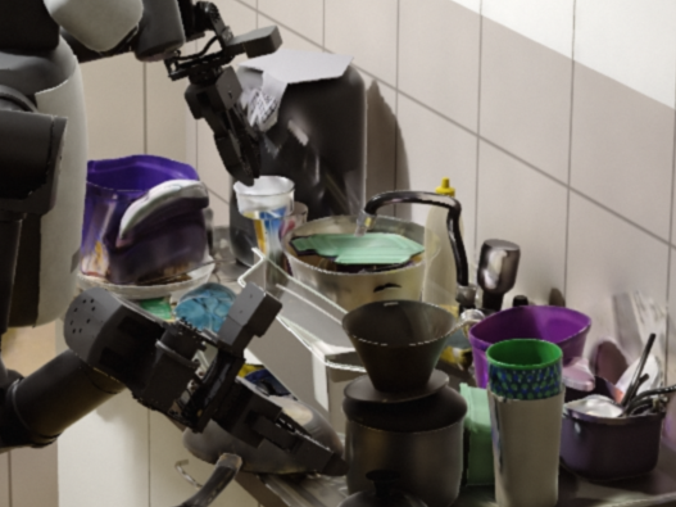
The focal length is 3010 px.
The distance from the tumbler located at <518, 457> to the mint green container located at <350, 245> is 0.78 metres.
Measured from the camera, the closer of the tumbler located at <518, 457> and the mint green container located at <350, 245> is the tumbler.
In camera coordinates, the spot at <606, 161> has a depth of 4.00 metres.
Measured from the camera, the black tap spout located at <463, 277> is 4.14 metres away.
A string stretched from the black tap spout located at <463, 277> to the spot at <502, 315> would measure 0.11 metres.
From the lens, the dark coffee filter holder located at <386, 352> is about 3.63 metres away.
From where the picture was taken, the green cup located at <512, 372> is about 3.66 metres away.
